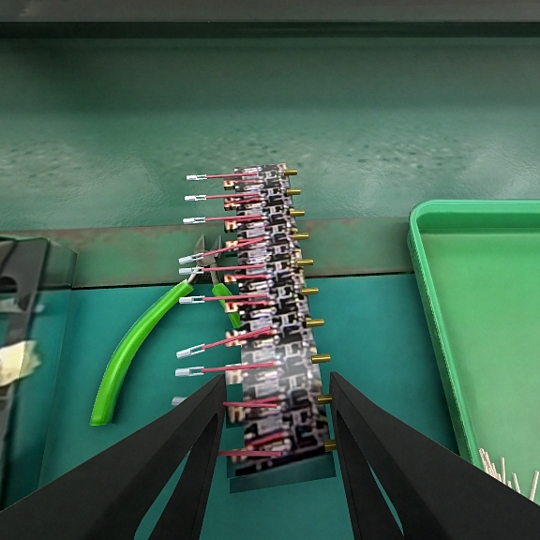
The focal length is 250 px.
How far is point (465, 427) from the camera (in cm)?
11.5
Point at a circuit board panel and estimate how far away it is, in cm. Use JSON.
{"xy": [283, 353], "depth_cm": 11.2}
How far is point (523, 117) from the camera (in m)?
0.27
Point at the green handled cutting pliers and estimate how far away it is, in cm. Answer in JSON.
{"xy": [104, 405], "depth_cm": 13.0}
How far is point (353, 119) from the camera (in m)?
0.26
